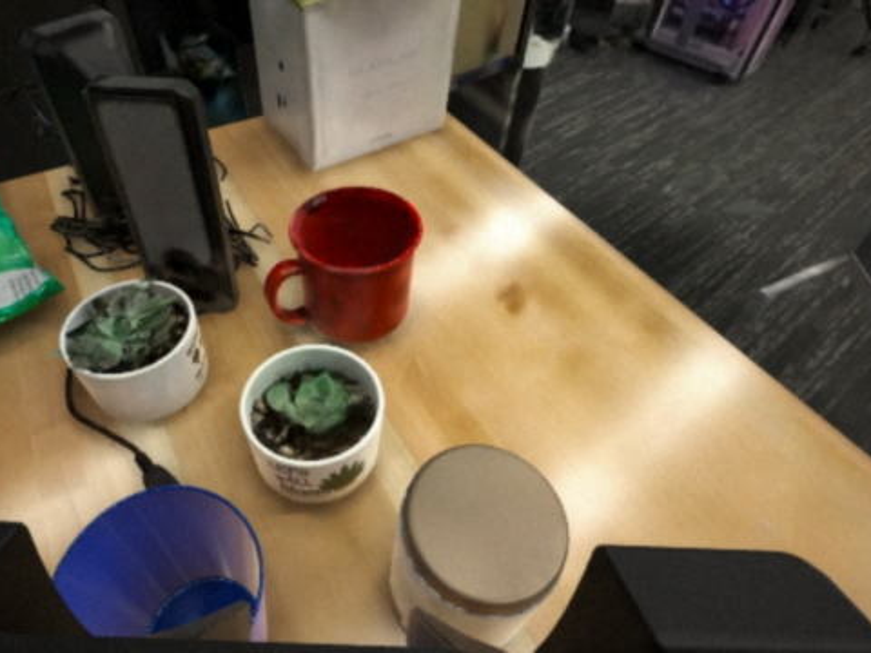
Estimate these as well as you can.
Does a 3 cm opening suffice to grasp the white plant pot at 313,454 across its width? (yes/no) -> no
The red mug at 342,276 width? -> 8.8 cm
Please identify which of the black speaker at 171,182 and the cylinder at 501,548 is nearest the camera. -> the cylinder
